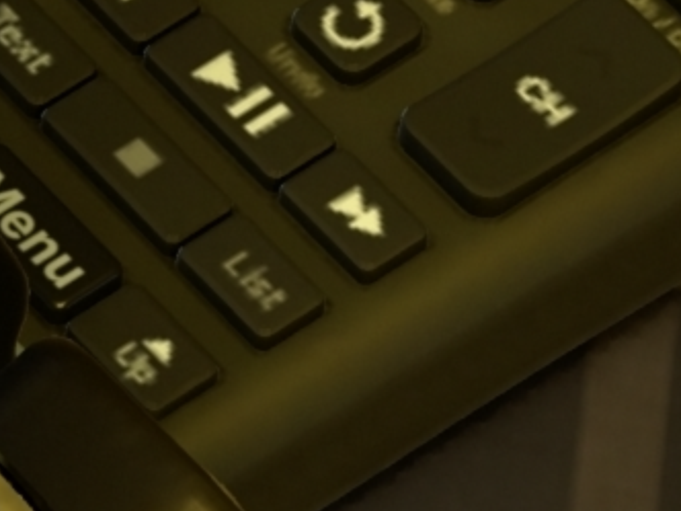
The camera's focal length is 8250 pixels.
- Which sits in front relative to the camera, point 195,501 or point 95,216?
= point 195,501
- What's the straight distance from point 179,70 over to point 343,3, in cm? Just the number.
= 1.4
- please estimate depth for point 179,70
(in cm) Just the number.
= 58.9
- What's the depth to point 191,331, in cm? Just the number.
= 57.8
